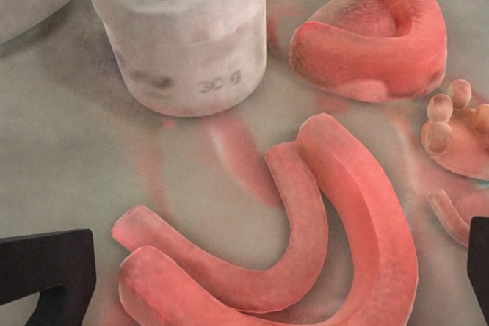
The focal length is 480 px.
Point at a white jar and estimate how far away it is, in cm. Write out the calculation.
Pixel: (164, 73)
Edges: (121, 72), (265, 53)
Size in pixels = √((265 − 121)² + (72 − 53)²) = 145 px
True size ≈ 4.3 cm
Distance from the camera = focal length × true size / size in pixels = 480 × 4.3 / 145 = 14.2 cm
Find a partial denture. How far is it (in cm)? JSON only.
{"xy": [479, 153], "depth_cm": 13.9}
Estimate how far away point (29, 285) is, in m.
0.084
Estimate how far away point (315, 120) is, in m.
0.134
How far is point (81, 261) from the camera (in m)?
0.105
